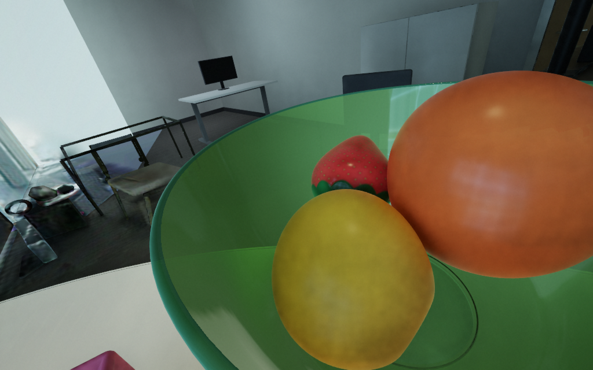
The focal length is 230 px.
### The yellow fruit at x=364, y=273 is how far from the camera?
approx. 6.4 cm

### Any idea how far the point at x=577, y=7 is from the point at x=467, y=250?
approx. 80.8 cm

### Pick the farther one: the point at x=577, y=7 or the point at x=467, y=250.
the point at x=577, y=7

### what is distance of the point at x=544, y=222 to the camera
approx. 5.8 cm

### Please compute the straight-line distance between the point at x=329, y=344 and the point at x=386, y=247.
approx. 3.2 cm

